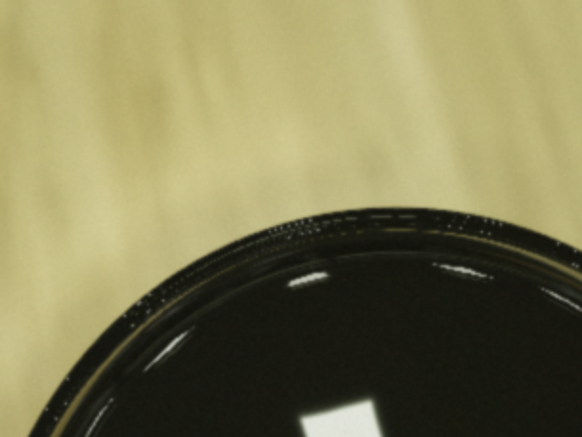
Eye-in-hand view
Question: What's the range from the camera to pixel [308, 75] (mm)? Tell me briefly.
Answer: Depth: 138mm.

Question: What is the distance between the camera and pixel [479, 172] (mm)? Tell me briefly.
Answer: I'd say 131mm.

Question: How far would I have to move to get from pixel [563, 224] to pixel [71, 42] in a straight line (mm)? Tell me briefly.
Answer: My estimate is 86mm.

